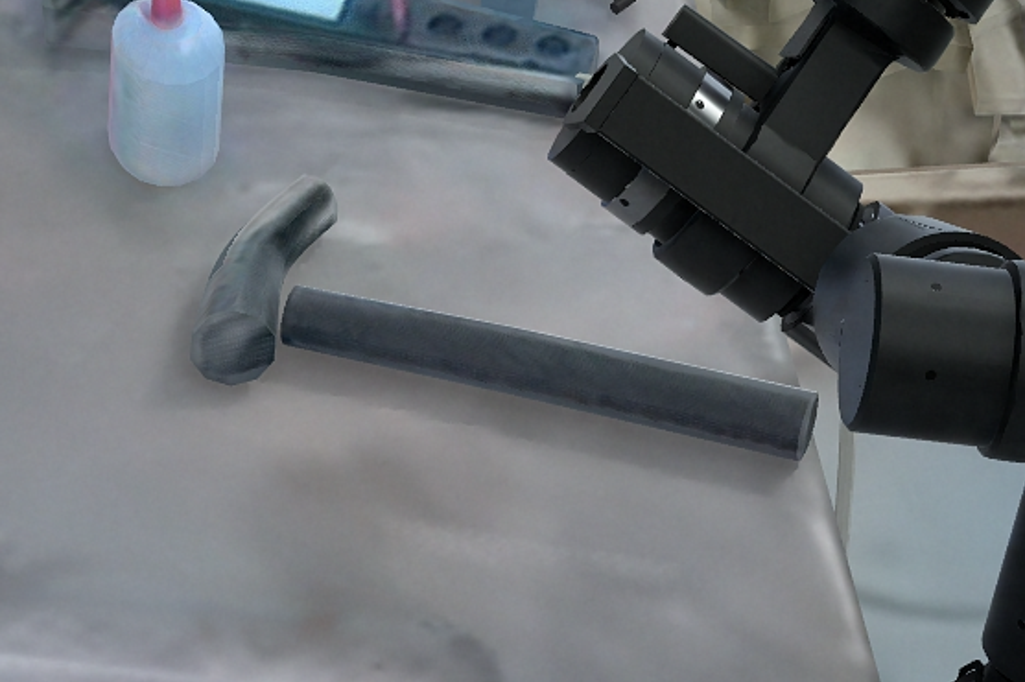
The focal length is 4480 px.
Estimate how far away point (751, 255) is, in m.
1.758
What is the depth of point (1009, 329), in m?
1.458
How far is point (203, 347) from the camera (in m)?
2.138
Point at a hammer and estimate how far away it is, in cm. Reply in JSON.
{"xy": [496, 362], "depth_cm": 212.7}
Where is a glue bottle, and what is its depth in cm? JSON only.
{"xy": [176, 126], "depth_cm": 222.6}
